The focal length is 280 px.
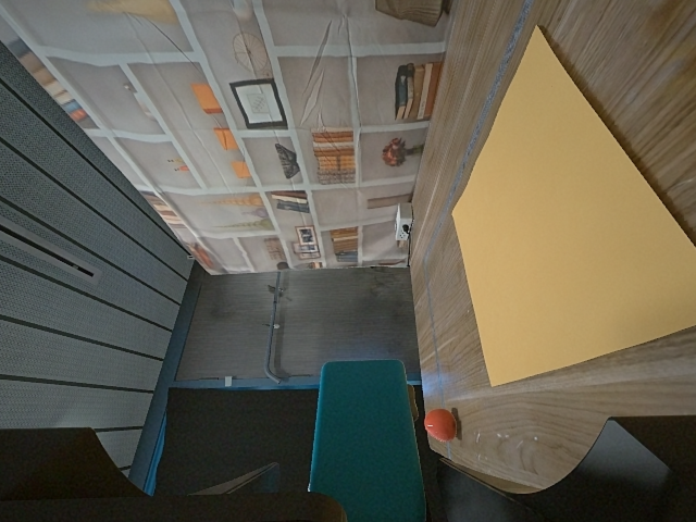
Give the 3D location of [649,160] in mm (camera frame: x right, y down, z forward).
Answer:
(189, -63, 160)

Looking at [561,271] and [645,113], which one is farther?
[561,271]

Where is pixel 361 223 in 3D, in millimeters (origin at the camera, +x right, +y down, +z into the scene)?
(59, -139, 1058)

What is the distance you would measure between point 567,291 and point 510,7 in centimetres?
33.9

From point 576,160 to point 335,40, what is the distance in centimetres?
52.3

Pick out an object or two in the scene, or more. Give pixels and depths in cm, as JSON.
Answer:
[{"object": "white power strip box", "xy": [404, 226], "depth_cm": 95.8}, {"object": "red ball", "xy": [436, 420], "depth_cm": 52.1}, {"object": "yellow sheet", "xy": [552, 194], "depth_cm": 24.6}]

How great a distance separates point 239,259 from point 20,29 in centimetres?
83.9

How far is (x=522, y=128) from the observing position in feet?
0.964

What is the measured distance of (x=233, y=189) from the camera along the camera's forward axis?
35.59 inches

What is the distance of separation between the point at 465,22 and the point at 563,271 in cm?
46.4

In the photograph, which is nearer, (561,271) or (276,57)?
(561,271)

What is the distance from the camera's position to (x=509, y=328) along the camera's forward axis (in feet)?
1.072

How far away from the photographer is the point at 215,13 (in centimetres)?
53.6

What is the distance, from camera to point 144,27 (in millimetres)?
567

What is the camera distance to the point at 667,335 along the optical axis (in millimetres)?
151

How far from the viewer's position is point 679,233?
0.461ft

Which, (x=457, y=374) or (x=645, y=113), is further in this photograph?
(x=457, y=374)

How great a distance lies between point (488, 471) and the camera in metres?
0.393
